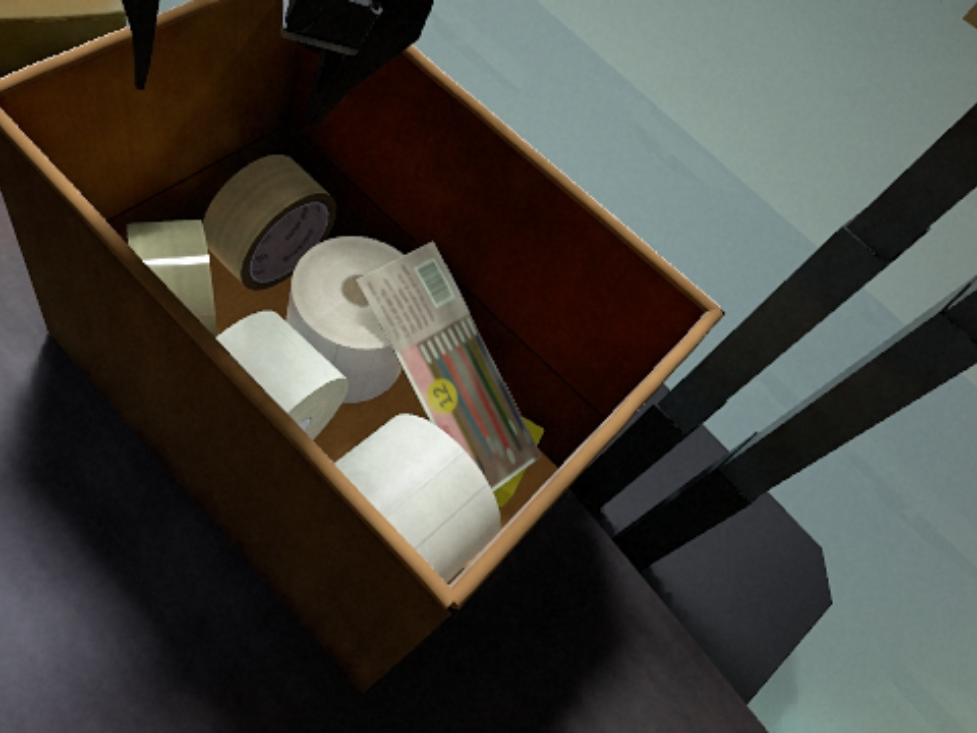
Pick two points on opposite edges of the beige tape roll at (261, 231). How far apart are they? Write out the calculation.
Real size: about 9.3 cm
Edge pixels: (223, 264), (311, 177)
Apparent size = sqrt((311 - 223)^2 + (264 - 177)^2) = 124 px
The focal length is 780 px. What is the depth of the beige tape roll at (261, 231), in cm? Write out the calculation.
Distance from the camera = focal length * real size / apparent size = 780 * 9.3 / 124 = 58.5 cm
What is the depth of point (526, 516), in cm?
33.8
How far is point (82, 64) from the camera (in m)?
0.42
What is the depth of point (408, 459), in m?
0.47
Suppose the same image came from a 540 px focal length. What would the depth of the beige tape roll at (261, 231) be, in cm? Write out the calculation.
Distance from the camera = focal length * real size / apparent size = 540 * 9.3 / 124 = 40.5 cm
